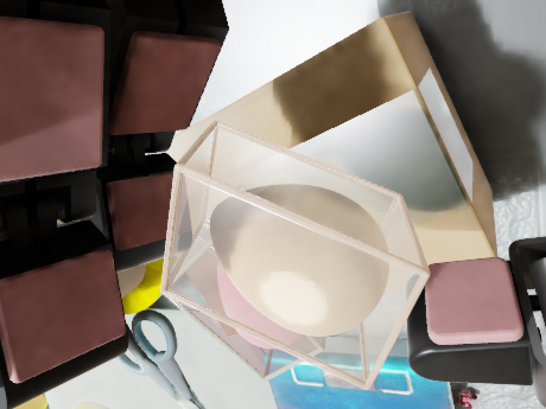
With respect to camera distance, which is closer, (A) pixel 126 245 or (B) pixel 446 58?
(A) pixel 126 245

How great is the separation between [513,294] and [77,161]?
0.326ft

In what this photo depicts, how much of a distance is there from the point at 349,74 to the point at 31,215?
125 mm

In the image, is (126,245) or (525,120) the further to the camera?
(525,120)

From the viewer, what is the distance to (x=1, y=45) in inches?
3.05

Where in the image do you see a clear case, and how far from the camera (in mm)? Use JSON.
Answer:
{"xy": [233, 250], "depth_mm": 122}

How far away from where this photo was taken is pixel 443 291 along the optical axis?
4.19 inches

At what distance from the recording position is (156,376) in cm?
42.0

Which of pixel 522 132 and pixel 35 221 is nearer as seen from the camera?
pixel 35 221

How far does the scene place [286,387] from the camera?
1.173ft

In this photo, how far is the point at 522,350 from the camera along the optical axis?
9.4 centimetres

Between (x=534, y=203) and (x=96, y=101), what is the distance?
0.802ft

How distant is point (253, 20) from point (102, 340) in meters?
0.221

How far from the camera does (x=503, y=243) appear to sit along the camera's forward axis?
0.871 ft

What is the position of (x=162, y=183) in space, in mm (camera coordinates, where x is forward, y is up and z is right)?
(132, 6, -32)

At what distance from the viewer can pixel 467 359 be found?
0.100m

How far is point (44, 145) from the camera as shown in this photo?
89 mm

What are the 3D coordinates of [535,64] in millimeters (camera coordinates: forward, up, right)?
(220, 73, 137)
